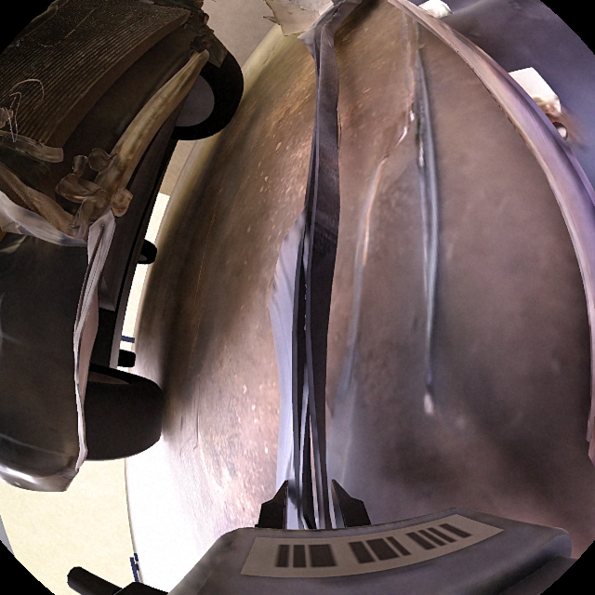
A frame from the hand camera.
1. Give me the depth of the spot at (x=75, y=444).
It's 23.6 cm away.
2. Work out how far the spot at (x=198, y=93) is from the camera's viewpoint.
It's about 90.5 cm away.
3. How far is the spot at (x=298, y=485) from me, looking through this camera?
11.4 cm from the camera.
4. For this photo, is the spot at (x=288, y=344) or the spot at (x=210, y=101) closer to the camera?
Looks like the spot at (x=288, y=344).
5. What is the distance between the camera and the spot at (x=331, y=266)?
Estimated at 16.1 cm.
6. Not the pixel distance, the real one: how far is the spot at (x=288, y=344) from the spot at (x=331, y=266)?
Best guess: 5.6 cm.
